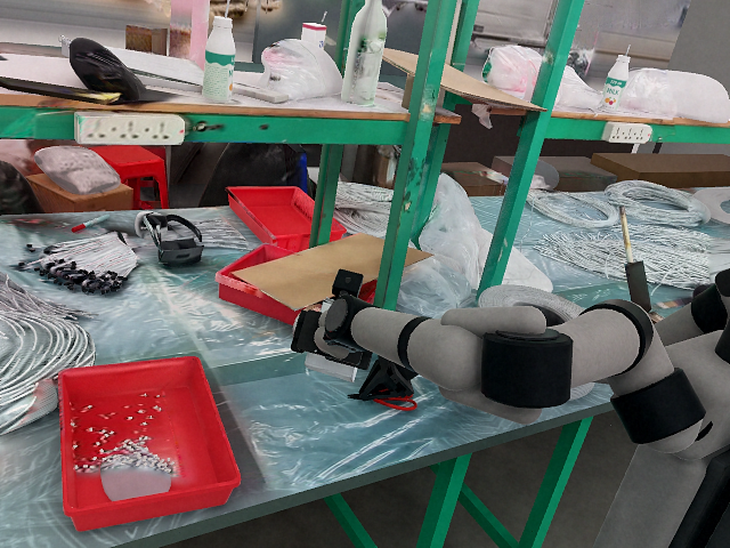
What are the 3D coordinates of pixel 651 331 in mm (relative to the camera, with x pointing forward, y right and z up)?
(826, 354, -71)

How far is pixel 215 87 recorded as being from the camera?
1.19m

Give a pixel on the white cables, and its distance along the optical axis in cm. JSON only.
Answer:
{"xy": [112, 264], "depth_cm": 164.9}

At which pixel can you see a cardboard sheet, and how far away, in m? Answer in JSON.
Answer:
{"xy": [449, 81], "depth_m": 1.510}

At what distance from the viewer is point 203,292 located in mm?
1634

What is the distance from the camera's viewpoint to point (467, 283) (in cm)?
185.3

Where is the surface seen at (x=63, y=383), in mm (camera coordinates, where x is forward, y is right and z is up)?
(1161, -523, -189)

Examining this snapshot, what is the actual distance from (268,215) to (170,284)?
574 millimetres

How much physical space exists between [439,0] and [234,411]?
0.88 metres

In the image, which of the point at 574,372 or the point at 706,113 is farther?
the point at 706,113

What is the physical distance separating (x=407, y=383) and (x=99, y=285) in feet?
2.46

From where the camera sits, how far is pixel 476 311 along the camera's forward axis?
68.5cm

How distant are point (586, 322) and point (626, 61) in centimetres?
127.6

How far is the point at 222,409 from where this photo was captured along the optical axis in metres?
1.26

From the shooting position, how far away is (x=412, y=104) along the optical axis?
1403 millimetres

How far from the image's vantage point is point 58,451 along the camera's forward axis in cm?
108.9

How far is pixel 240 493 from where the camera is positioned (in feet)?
3.53

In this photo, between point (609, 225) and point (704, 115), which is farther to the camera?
point (609, 225)

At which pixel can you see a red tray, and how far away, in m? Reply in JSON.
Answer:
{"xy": [139, 414], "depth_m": 1.196}

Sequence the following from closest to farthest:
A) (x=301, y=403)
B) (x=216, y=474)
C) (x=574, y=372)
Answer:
(x=574, y=372)
(x=216, y=474)
(x=301, y=403)
